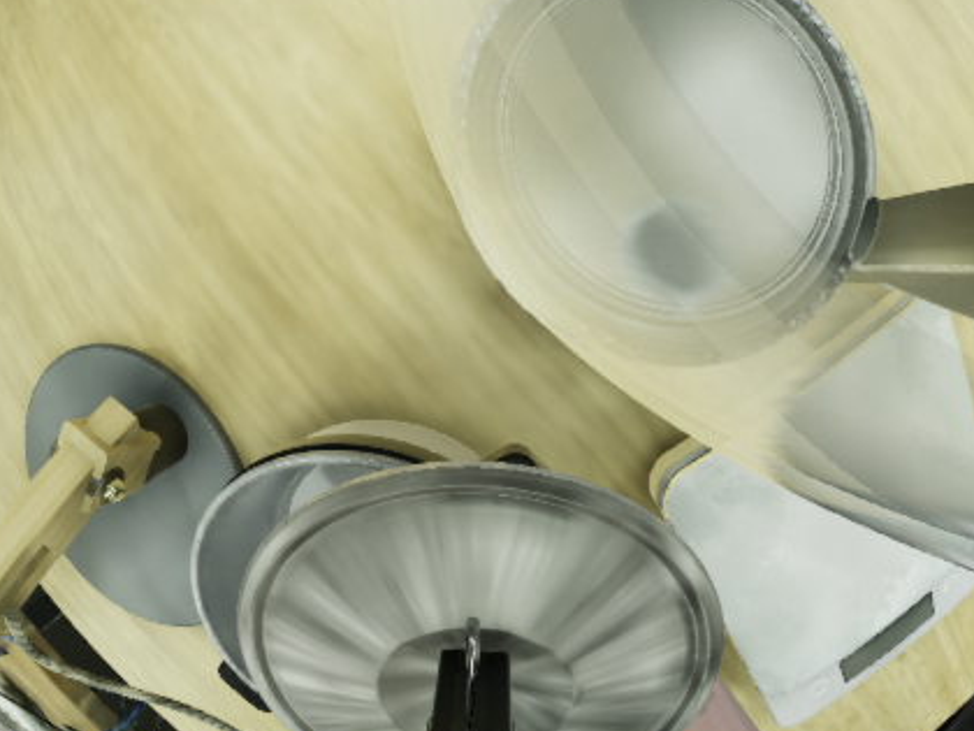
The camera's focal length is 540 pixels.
**Question:** What's the spacing between the jaw tips and the desk lamp near (137, 439)? Roughly is fine.
**Answer:** About 14 cm

